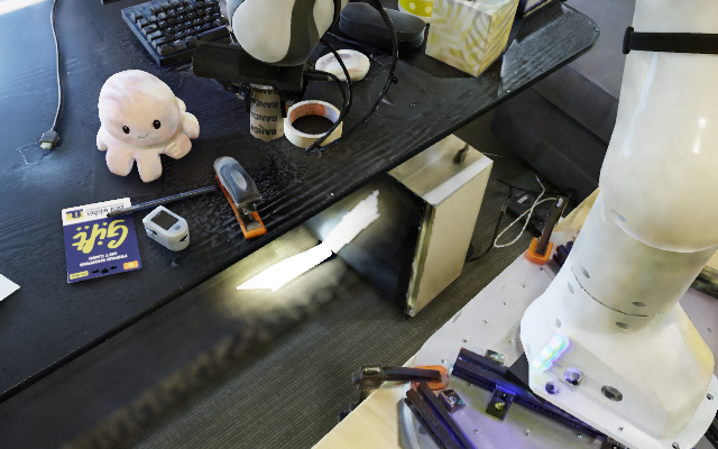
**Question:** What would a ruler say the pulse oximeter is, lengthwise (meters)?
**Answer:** Approx. 0.066 m

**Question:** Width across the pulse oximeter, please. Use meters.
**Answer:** Approx. 0.045 m

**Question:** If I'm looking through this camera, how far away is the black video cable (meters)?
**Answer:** Approx. 0.998 m

